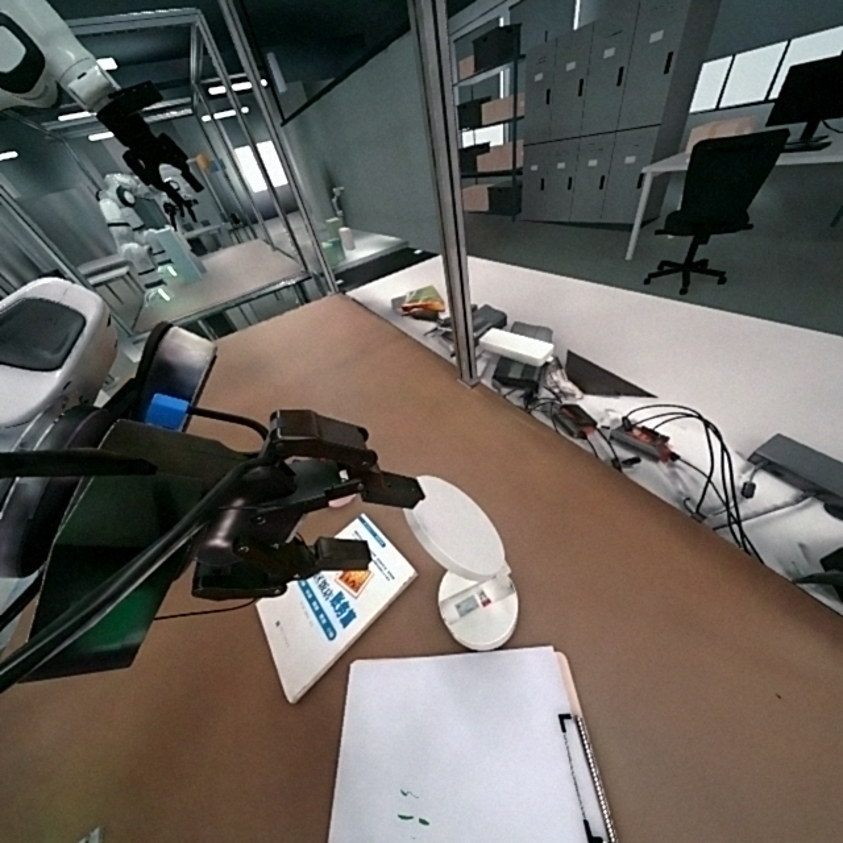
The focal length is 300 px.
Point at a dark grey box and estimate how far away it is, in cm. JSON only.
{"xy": [818, 477], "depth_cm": 50.3}
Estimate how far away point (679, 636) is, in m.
0.408
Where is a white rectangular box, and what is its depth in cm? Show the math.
Position in the image: (526, 345)
Opposite edges: (482, 336), (552, 357)
Span in pixels = sqrt((552 - 482)^2 + (357 - 336)^2) = 73 px
Physical span: about 22.2 cm
Distance from the camera = focal length * physical span / span in pixels = 300 * 22.2 / 73 = 91.2 cm
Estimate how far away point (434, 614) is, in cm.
48.1
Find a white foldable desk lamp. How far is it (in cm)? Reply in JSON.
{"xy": [474, 576], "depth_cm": 25.3}
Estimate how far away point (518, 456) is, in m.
0.671
